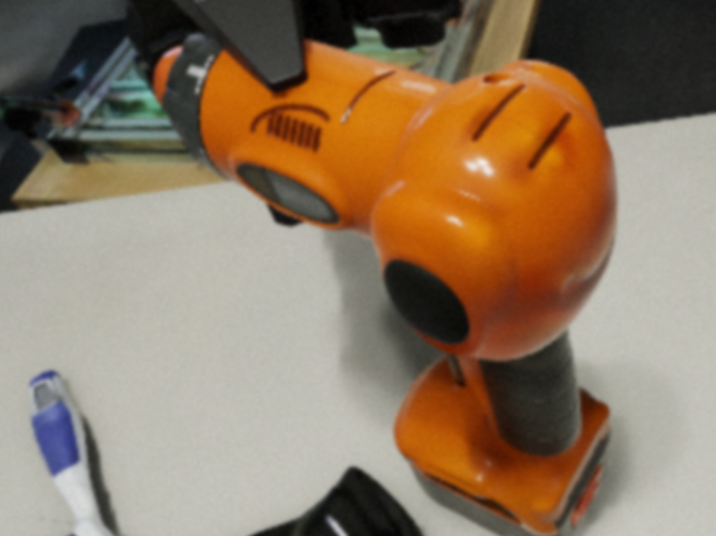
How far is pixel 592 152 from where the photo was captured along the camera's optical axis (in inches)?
6.63

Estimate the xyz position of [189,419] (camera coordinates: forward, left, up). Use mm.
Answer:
(466, 106, -100)

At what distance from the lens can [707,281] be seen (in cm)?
41.3

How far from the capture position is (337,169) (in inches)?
7.68

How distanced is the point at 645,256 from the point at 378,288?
0.600 feet

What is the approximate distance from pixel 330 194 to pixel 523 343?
0.07 metres

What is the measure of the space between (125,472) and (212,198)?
0.25 metres

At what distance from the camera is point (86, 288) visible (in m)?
0.58

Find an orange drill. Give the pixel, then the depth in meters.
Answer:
(526,152), 0.163 meters

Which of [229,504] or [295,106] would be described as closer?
[295,106]

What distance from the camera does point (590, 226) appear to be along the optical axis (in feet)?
0.56

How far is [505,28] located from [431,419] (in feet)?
2.35

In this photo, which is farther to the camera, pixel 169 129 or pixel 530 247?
pixel 169 129

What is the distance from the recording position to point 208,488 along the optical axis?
42.7 cm

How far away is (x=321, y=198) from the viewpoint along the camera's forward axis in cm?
20.3

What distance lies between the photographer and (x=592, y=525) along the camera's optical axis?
0.34m

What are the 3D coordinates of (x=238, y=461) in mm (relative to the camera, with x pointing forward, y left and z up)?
(433, 71, -119)

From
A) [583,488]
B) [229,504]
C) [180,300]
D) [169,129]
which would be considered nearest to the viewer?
[583,488]
